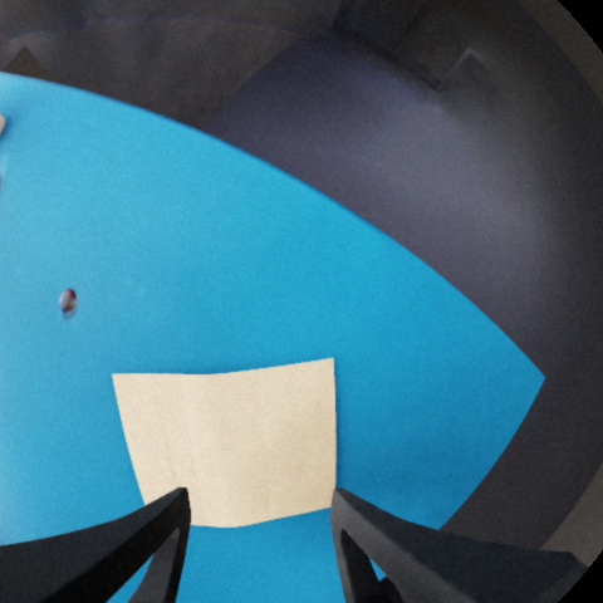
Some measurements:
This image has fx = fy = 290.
What lateral offset do the fingertips have to make up to be aligned with the thin beige sheet at (x=233, y=451) in cm? Left by 1.2 cm
What left/right and up/down correction puts point (x=253, y=371) dead ahead of the jaws in cm? Left by 0.3 cm; up by 3.7 cm
How far must I push the gripper forward so the fingertips line up with the thin beige sheet at (x=233, y=451) in cm? 3.8 cm
